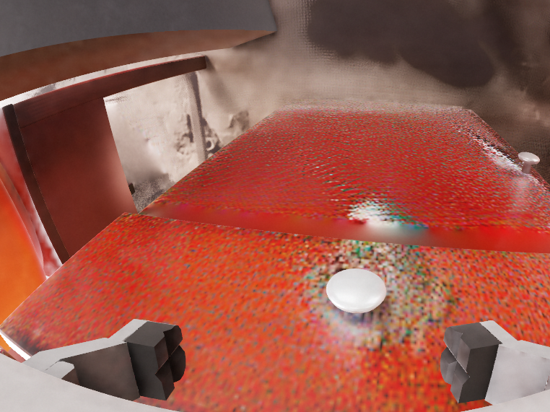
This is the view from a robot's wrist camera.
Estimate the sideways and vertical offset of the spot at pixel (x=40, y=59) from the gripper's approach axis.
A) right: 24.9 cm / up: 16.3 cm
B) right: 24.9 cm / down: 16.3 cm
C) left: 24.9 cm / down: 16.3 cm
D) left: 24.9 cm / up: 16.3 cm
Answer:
D) left: 24.9 cm / up: 16.3 cm
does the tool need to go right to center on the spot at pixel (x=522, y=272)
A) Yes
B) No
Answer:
A) Yes
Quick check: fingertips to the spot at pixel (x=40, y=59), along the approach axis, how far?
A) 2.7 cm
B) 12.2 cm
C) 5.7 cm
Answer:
B) 12.2 cm
